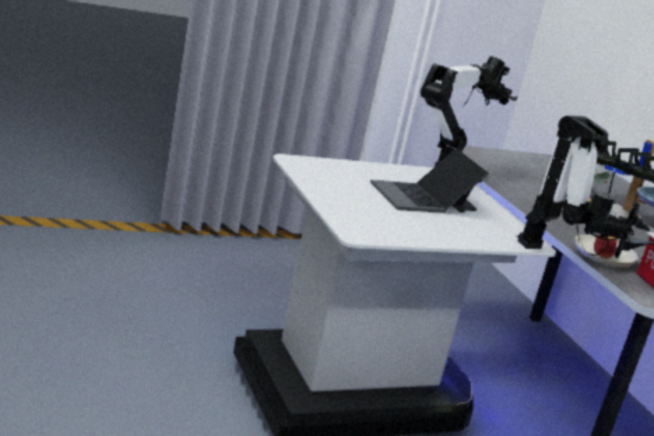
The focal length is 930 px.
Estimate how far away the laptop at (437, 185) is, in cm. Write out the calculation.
Real size ≈ 32.6 cm
Edges: (390, 202), (483, 169)
Size in pixels = sqrt((483 - 390)^2 + (202 - 169)^2) = 99 px
Depth = focal length * real size / size in pixels = 930 * 32.6 / 99 = 306.2 cm
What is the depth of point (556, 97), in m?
4.23
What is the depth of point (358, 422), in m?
2.92
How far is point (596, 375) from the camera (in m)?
3.80
